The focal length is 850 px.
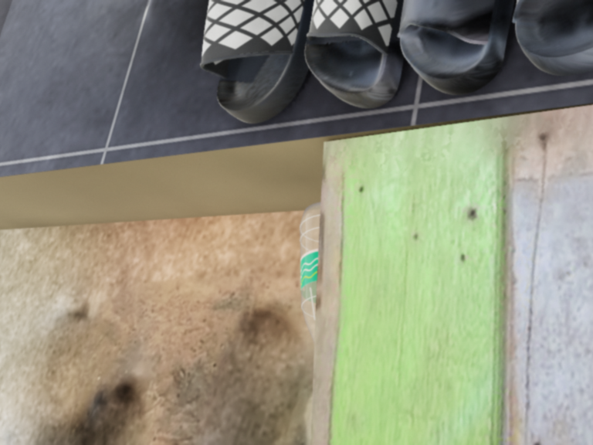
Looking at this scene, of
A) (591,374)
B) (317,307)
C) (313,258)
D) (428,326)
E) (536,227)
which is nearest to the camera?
(591,374)

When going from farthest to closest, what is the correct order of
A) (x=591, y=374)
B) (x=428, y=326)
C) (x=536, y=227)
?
(x=428, y=326) > (x=536, y=227) > (x=591, y=374)

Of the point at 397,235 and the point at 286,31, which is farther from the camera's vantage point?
the point at 286,31

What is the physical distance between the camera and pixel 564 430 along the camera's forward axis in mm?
623

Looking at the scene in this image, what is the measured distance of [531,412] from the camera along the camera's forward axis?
641 millimetres

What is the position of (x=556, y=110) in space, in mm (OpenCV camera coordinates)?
(203, -87, 660)

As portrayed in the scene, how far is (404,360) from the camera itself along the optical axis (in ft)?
2.35

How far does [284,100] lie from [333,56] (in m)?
0.07

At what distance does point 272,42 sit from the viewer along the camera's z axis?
0.82m

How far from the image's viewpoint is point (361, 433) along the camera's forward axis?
2.412 feet

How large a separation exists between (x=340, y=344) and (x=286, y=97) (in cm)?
24.5

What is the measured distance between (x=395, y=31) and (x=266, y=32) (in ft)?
0.43

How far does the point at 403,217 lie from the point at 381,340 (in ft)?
0.35

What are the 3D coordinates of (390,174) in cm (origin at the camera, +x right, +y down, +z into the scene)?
(8.3, -4.3, 75.0)

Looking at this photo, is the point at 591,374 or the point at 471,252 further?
the point at 471,252

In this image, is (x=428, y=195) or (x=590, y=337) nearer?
(x=590, y=337)

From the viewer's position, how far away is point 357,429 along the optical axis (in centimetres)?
73.8

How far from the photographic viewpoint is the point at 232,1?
82.7 centimetres

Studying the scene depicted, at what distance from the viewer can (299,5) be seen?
83.8cm

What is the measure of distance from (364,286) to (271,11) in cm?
28.2

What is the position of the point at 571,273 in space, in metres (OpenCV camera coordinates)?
(0.207, 0.039, 0.635)

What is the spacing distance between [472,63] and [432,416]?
0.29 metres

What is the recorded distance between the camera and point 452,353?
2.262ft
